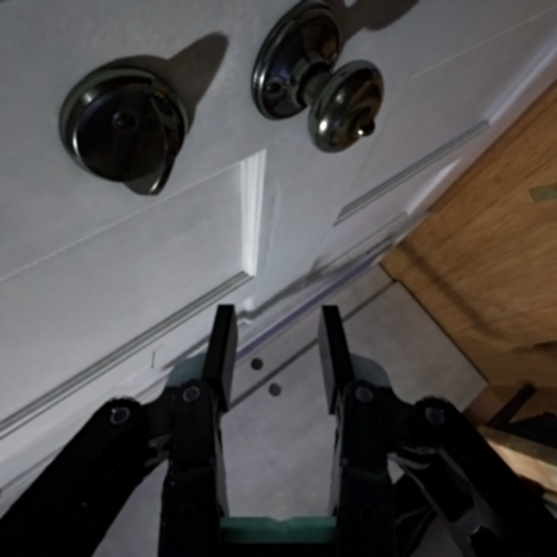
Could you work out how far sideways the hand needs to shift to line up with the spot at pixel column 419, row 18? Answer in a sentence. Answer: I need to move sideways to line up with the spot at pixel column 419, row 18, and the move is 109 mm right.
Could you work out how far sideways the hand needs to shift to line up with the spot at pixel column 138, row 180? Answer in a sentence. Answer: I need to move sideways to line up with the spot at pixel column 138, row 180, and the move is 74 mm left.
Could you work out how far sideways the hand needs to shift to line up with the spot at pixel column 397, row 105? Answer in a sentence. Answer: I need to move sideways to line up with the spot at pixel column 397, row 105, and the move is 145 mm right.
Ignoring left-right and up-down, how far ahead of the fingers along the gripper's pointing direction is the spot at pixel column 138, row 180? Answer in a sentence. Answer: The spot at pixel column 138, row 180 lies ahead of the gripper tips, along the gripper axis, by 61 mm.
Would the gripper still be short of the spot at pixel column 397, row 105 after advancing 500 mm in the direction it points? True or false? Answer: false
